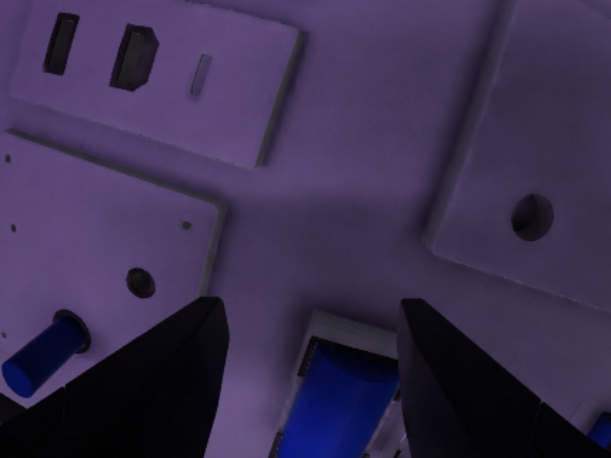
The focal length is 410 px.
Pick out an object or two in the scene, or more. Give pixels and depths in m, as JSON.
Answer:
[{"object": "large blue cylinder", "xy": [330, 407], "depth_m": 0.130}, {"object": "short blue cylinder", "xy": [40, 363], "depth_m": 0.129}]

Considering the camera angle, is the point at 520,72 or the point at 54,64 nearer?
the point at 520,72

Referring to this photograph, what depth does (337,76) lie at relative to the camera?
0.134 metres

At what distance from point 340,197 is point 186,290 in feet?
0.218

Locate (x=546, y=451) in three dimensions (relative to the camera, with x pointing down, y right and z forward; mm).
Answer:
(22, 23, 31)

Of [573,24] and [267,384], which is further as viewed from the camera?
[267,384]

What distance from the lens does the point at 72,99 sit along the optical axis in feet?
0.443

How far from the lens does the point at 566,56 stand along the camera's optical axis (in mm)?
111

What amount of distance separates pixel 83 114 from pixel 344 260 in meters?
0.113

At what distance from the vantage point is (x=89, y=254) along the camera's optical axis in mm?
150

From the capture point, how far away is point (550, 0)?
0.350ft

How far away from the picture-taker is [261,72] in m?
0.127

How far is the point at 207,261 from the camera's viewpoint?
5.80 inches

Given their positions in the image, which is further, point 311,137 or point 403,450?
point 403,450

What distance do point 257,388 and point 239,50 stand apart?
134 millimetres

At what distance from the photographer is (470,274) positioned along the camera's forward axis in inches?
5.78

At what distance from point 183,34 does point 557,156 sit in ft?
0.442

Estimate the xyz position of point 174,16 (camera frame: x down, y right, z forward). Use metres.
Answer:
(-0.073, -0.047, 0.125)
